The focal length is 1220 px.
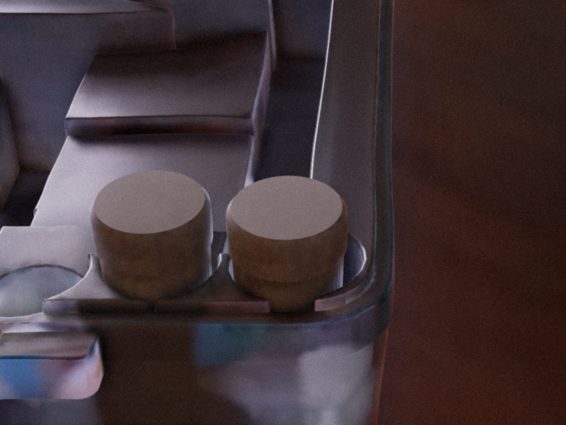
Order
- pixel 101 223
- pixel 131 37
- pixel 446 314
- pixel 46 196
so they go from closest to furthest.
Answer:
pixel 101 223, pixel 46 196, pixel 446 314, pixel 131 37

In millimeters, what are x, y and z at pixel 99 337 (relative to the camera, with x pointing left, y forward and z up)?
(48, 323, -33)

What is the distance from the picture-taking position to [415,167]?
540 mm

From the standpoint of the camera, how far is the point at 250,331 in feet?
1.046

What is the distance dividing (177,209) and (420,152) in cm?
24.8

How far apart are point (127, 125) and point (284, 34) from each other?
0.102 metres

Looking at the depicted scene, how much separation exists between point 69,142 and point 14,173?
74mm

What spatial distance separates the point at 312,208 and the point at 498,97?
29.1cm

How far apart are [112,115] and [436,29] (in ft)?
0.815

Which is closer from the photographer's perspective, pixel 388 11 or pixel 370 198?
pixel 370 198

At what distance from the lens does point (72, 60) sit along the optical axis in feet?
1.626

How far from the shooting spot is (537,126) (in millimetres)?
564

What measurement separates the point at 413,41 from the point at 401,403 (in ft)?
0.874

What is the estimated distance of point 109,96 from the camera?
0.466 m

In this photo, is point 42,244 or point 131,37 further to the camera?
point 131,37

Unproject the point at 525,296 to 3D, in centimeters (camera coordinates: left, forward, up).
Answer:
(-9.2, 46.5, -3.2)

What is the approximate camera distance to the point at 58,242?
1.204 feet

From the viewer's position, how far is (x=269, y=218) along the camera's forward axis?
315mm

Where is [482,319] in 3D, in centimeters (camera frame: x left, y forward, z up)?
(-7.4, 45.5, -4.0)

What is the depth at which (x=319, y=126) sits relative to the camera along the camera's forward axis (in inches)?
15.49

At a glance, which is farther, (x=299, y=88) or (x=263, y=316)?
(x=299, y=88)

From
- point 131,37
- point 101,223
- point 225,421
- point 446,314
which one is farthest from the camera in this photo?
point 131,37

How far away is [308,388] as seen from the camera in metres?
0.331
